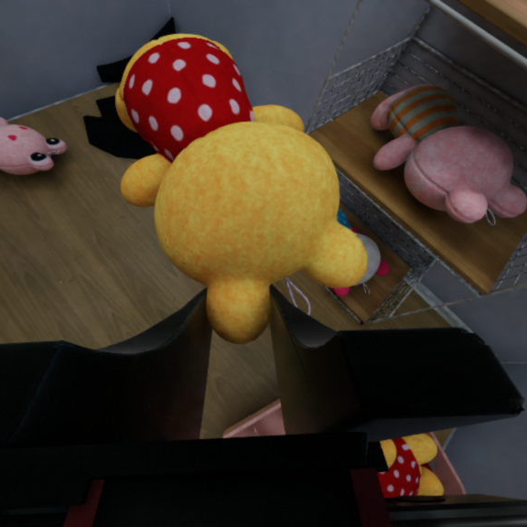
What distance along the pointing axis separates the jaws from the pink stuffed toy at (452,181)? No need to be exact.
13cm
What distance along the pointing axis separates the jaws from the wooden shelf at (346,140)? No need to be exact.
26cm
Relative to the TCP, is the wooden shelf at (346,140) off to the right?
yes
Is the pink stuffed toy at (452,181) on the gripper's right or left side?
right
